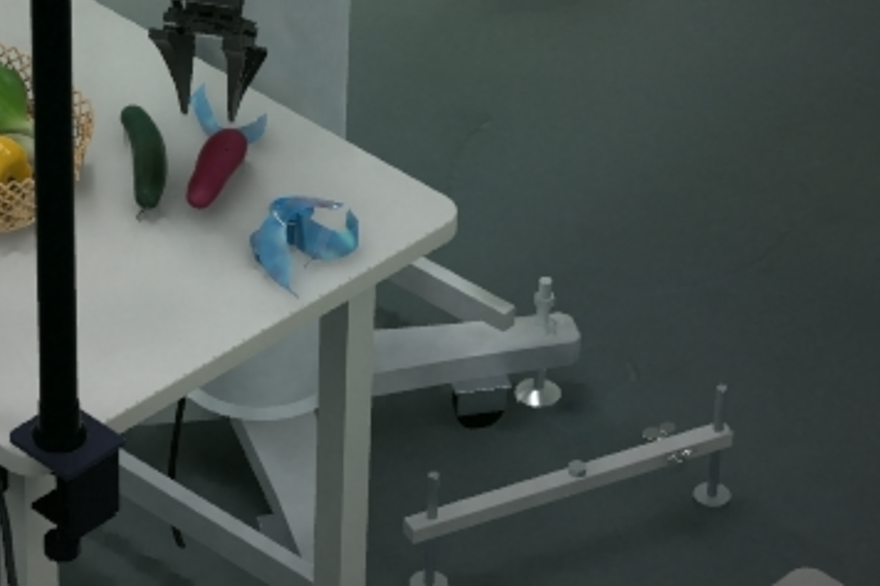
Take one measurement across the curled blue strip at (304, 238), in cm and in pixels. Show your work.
Actual size: about 6.8 cm
Edges: (276, 210), (326, 259)
Apparent size = sqrt((326 - 276)^2 + (259 - 210)^2) = 70 px
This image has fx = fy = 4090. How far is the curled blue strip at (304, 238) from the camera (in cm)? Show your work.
Depth = focal length * actual size / apparent size = 4090 * 6.8 / 70 = 397.3 cm
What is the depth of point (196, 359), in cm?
385.4
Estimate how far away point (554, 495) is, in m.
4.71
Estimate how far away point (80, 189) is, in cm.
408.1
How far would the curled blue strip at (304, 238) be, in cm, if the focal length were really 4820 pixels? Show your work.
Depth = focal length * actual size / apparent size = 4820 * 6.8 / 70 = 468.2 cm
